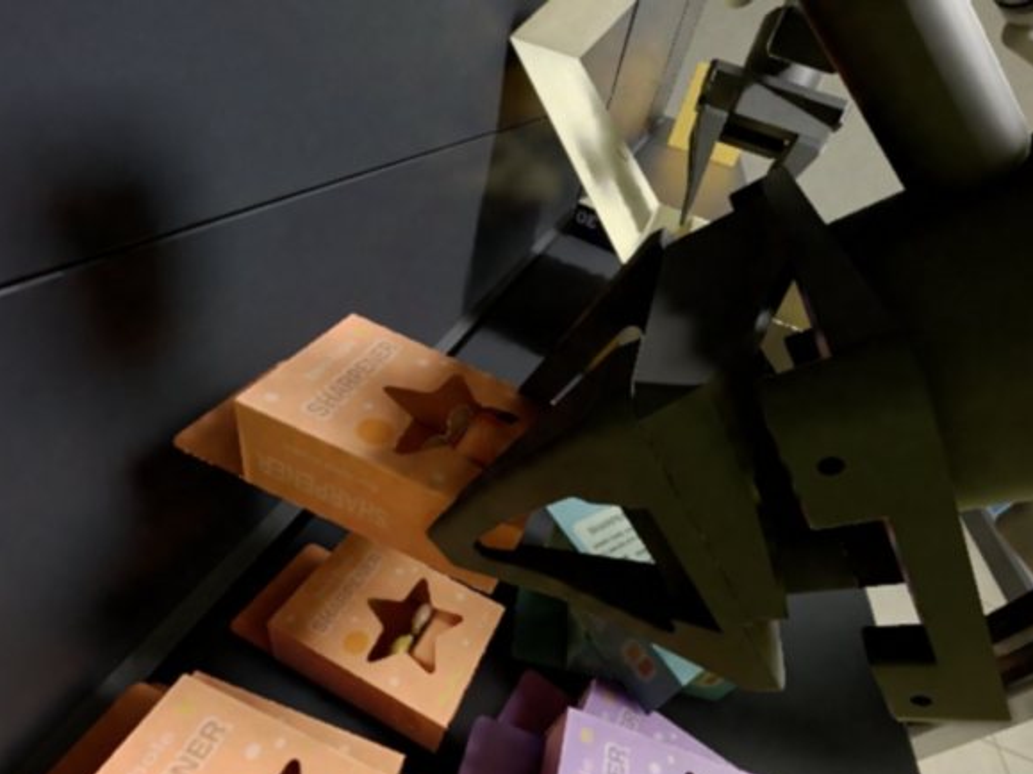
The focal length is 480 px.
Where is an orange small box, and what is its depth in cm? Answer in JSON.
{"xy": [375, 436], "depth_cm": 11.9}
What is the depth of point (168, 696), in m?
0.13
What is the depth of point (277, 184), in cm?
16.1
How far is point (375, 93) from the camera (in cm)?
19.3
